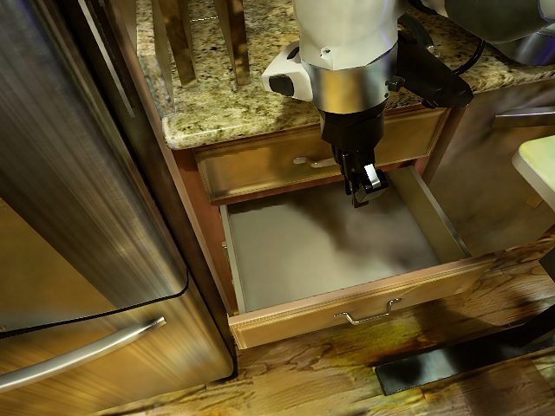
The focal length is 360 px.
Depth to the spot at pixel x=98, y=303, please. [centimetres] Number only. 55.7
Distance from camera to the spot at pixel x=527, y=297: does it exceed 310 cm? no
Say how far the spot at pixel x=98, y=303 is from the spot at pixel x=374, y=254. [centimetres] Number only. 52.5
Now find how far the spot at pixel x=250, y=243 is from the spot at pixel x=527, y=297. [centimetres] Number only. 109.7
